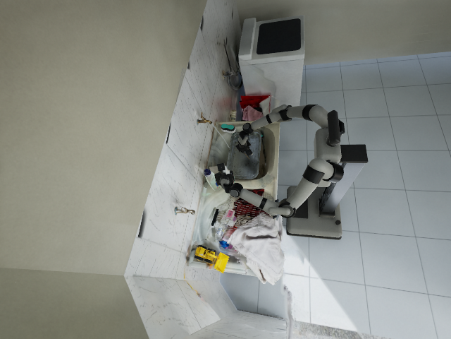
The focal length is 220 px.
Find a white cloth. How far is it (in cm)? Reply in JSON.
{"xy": [266, 255], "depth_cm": 134.4}
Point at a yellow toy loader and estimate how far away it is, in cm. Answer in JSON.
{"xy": [201, 253], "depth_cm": 136.5}
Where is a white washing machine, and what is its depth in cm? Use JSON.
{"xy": [280, 65], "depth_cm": 219.4}
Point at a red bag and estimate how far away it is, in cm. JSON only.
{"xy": [248, 101], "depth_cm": 254.8}
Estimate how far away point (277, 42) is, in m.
2.20
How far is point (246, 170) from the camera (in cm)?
174.5
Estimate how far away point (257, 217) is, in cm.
148.1
